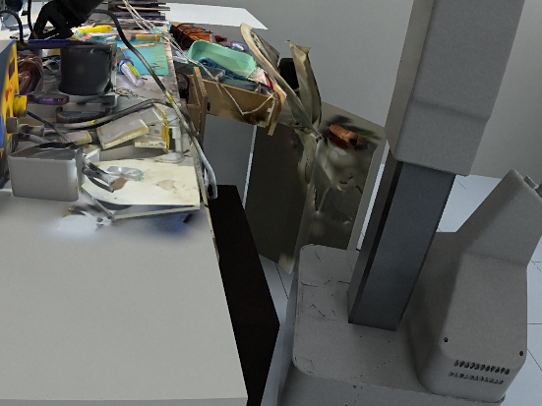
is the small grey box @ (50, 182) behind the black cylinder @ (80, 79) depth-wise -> No
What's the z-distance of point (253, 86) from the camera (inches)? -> 51.9 inches
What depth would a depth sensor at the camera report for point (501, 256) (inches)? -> 42.6 inches
